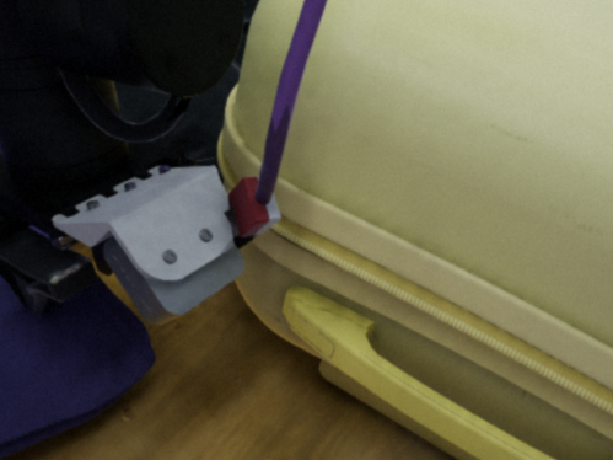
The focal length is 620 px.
pixel x=442, y=381 camera distance (cm): 31.9
camera depth of pixel x=154, y=391 (cm): 36.4
camera range to pixel x=358, y=71 (cm): 25.1
Distance (pixel x=442, y=381, pixel x=503, y=194) (cm): 12.0
